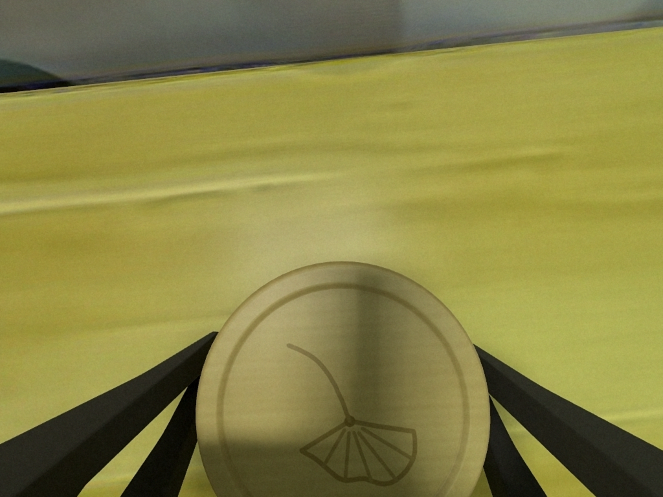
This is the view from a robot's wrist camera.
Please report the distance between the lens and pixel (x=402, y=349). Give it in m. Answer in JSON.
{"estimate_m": 0.071}

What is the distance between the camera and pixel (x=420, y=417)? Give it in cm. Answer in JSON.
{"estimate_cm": 6.9}

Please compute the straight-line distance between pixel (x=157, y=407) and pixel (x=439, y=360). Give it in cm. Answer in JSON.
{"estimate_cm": 7.7}

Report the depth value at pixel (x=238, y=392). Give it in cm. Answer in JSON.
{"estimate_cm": 7.0}

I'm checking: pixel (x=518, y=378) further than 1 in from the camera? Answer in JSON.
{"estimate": true}

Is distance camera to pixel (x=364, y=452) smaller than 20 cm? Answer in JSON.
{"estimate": true}

